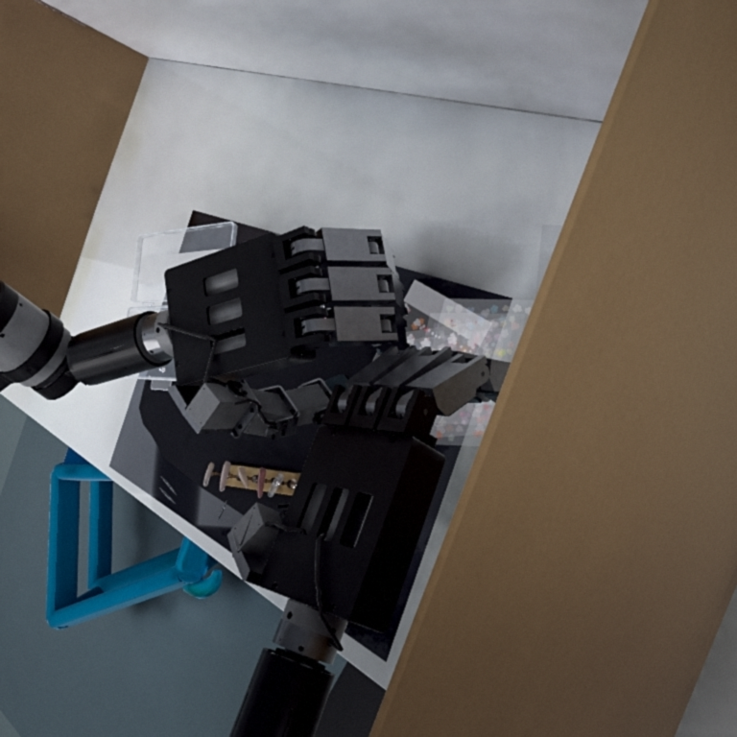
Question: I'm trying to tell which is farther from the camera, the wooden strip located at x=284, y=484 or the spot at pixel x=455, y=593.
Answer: the wooden strip located at x=284, y=484

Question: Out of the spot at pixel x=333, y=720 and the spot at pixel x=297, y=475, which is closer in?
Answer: the spot at pixel x=297, y=475

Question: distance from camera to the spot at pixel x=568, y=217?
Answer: around 28.5 centimeters

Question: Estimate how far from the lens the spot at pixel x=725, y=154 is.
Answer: around 35.2 centimeters

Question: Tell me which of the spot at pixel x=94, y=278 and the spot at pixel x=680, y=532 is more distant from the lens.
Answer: the spot at pixel x=94, y=278

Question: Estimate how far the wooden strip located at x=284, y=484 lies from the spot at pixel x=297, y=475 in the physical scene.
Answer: around 1.8 centimeters

